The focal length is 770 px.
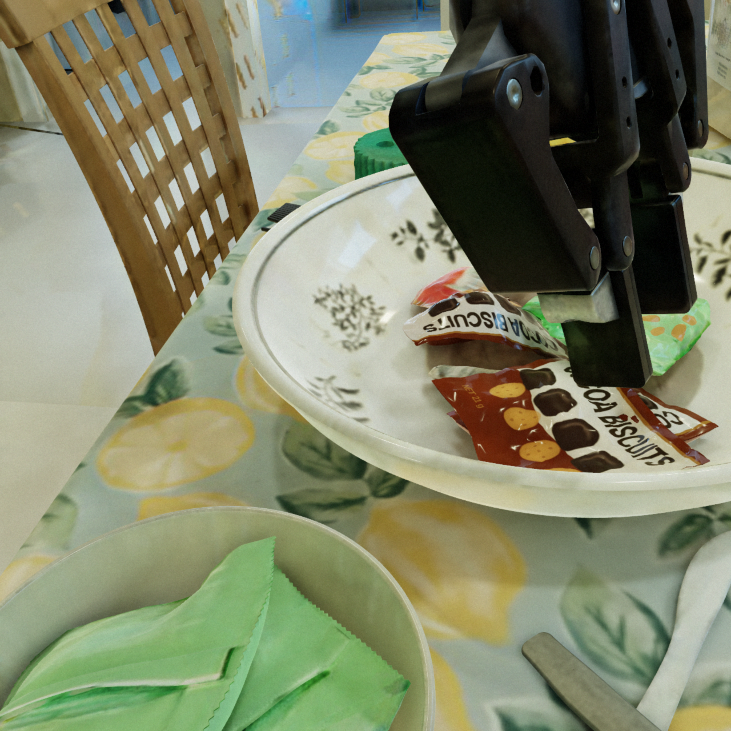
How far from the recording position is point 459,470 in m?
0.270

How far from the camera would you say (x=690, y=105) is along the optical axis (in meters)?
0.232

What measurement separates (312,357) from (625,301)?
0.730 ft

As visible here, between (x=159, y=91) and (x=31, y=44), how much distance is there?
0.244 metres

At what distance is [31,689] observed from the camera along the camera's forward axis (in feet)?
0.703

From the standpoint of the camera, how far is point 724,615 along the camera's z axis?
0.971 ft

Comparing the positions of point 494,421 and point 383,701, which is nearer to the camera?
point 383,701

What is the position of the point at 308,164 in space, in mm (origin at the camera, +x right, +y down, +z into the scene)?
(-54, -191, 735)

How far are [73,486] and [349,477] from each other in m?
0.139

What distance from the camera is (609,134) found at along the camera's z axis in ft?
0.597

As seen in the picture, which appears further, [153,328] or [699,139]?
[153,328]

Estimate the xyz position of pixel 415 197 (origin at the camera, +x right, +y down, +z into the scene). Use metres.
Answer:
(0.033, -0.111, 0.514)

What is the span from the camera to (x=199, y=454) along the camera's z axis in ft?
1.304

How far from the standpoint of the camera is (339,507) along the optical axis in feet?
1.178

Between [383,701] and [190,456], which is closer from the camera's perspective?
[383,701]

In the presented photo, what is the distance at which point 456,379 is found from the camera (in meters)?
0.370

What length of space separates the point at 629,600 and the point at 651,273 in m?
0.137
